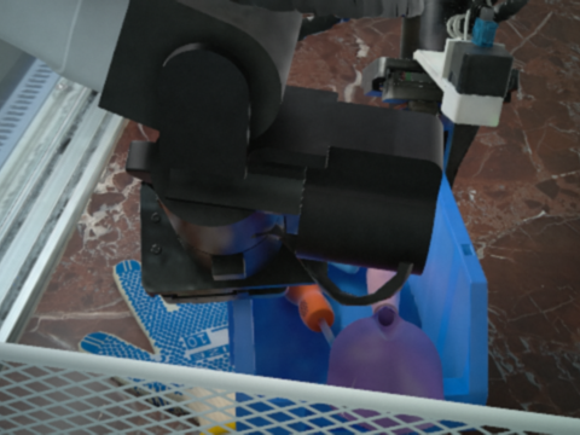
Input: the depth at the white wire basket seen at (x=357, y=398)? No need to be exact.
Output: The distance from the camera to the white wire basket seen at (x=357, y=398) is 0.20 m.
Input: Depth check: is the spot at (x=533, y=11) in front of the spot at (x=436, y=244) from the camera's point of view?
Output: no
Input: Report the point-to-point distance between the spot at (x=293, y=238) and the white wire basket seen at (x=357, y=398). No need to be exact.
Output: In the real scene, the spot at (x=293, y=238) and the white wire basket seen at (x=357, y=398) are separated by 0.24 m, point to point.
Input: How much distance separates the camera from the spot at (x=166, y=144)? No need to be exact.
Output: From the viewpoint of this photo, the spot at (x=166, y=144) is 0.35 m away.
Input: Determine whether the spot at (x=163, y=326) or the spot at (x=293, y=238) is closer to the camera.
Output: Between the spot at (x=163, y=326) and the spot at (x=293, y=238), the lens is nearest to the spot at (x=293, y=238).
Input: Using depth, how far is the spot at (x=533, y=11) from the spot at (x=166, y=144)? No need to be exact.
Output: The actual distance between the spot at (x=533, y=11) and the spot at (x=166, y=144) is close to 0.91 m.
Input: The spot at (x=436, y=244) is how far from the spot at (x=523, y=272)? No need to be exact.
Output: The spot at (x=436, y=244) lies at a distance from the spot at (x=523, y=272) of about 0.20 m.
